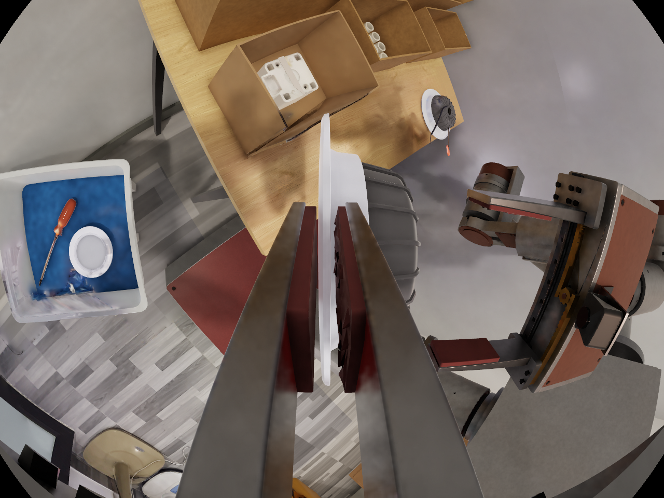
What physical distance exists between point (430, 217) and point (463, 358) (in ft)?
2.930

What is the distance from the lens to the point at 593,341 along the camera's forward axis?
87mm

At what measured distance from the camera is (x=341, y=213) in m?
0.067

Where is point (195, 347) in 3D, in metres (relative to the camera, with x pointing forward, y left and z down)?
(1.044, 0.613, 0.443)

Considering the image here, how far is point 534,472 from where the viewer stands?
17.8 cm

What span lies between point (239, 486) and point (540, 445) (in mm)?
404

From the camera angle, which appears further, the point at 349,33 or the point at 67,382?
the point at 67,382

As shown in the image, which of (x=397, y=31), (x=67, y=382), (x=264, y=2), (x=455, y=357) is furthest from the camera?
(x=67, y=382)

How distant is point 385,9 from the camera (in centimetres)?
33.4

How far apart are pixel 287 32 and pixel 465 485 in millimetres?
356

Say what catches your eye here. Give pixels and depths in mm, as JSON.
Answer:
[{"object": "small cardboard box", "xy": [239, 96], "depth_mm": 245}, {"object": "downlight", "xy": [432, 108], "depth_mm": 503}, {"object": "screwdriver", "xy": [68, 207], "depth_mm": 410}, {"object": "translucent plastic basket", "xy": [119, 300], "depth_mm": 480}]

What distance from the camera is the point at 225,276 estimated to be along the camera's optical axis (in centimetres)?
80.3

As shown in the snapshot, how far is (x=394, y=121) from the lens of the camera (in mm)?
467

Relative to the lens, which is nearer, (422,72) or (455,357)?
(455,357)

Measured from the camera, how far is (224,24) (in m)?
0.218

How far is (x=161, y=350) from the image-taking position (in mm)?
950

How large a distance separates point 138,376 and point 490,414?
1287mm

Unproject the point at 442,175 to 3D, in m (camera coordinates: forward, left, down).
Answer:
(0.803, -0.360, -0.241)
